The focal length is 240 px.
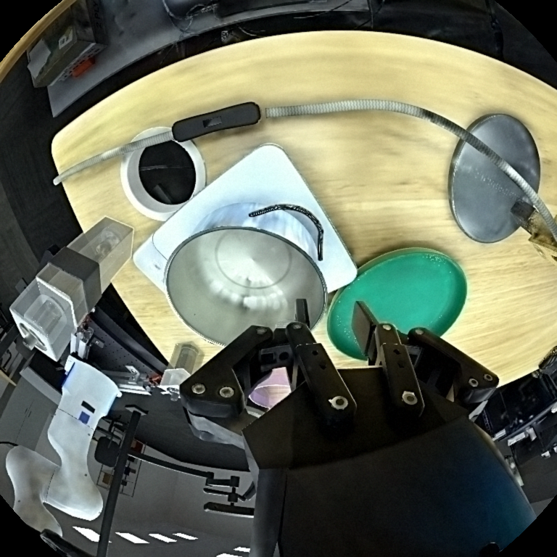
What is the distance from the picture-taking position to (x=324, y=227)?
0.195m

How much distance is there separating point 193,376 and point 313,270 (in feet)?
0.493

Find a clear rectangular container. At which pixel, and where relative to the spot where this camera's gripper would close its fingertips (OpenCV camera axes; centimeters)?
(81,279), offset (-19.6, -2.3, -1.7)

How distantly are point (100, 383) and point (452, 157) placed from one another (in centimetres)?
75.8

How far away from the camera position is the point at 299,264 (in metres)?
0.217

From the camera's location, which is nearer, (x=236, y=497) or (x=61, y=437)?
(x=61, y=437)

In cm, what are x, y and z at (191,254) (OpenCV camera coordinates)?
(-7.7, -2.2, 20.6)

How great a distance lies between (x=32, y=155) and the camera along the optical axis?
2.536 feet

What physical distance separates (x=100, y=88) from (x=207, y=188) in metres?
1.182

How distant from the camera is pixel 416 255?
0.231 metres

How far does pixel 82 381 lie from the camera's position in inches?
16.34

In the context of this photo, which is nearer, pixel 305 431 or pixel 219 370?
pixel 305 431

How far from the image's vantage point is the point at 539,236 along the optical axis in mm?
135

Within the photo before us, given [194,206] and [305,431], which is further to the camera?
[194,206]

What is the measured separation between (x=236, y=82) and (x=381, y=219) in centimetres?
17.7

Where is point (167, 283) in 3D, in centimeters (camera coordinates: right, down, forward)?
(-8.1, 0.3, 16.4)

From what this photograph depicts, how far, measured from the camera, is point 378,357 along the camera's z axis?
10.3 centimetres

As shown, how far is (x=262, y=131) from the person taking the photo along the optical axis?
171 mm

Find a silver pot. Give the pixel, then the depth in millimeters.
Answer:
(209, 281), 230 millimeters
